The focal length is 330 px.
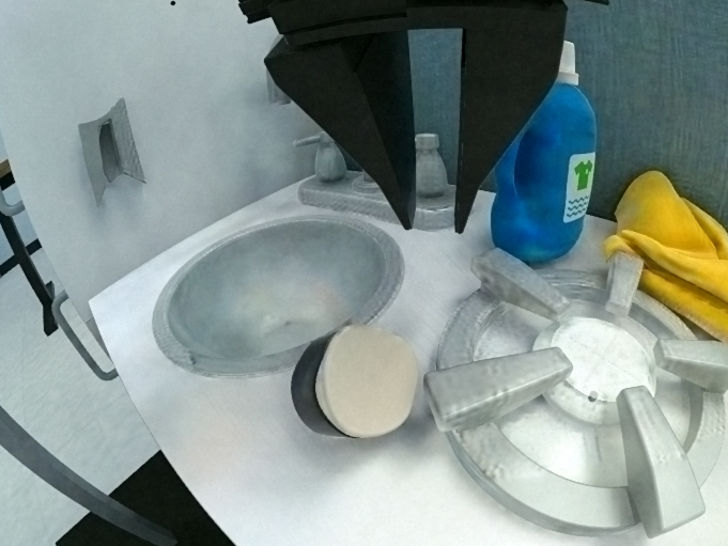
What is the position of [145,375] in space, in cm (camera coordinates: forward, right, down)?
(13.5, -10.9, 5.0)

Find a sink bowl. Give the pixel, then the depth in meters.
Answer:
[246, 301], 0.247 meters

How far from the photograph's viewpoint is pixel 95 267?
0.20 metres

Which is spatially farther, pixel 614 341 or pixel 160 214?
pixel 160 214

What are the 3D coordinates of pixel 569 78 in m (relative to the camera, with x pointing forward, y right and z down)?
(0.125, 0.101, -0.100)

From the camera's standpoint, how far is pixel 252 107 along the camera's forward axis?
278 mm

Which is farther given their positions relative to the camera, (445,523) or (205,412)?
(205,412)

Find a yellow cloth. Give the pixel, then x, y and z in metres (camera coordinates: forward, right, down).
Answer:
[708,253], at (0.118, 0.200, -0.014)

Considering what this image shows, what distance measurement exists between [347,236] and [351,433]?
0.18 metres

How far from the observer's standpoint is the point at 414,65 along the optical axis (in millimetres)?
253

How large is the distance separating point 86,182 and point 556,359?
299mm

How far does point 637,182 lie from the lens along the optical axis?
17.5 centimetres

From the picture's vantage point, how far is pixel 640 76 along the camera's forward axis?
144 mm

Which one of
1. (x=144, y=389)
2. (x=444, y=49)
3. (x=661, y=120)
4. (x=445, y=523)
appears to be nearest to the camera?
(x=445, y=523)

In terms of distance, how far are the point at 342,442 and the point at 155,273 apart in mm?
203

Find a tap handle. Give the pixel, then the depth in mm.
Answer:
[335,171], 278 mm

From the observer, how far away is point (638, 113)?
159mm

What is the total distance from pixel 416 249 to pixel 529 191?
3.04 inches

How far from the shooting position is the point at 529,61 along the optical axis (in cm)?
5.1

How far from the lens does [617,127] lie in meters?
0.18
